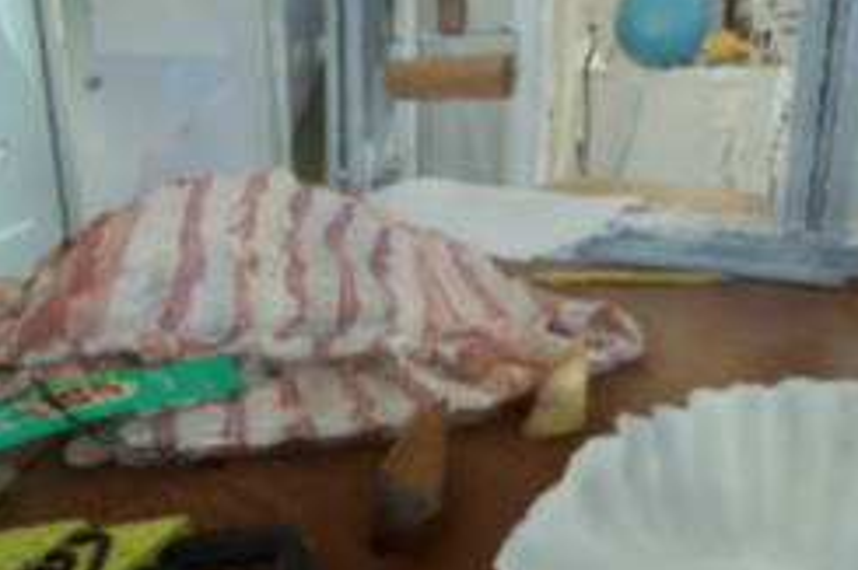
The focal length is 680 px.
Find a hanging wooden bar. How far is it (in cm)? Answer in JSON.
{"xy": [407, 75], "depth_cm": 62.2}
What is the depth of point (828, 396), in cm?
22.2
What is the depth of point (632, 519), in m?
0.187
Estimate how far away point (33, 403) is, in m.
0.263
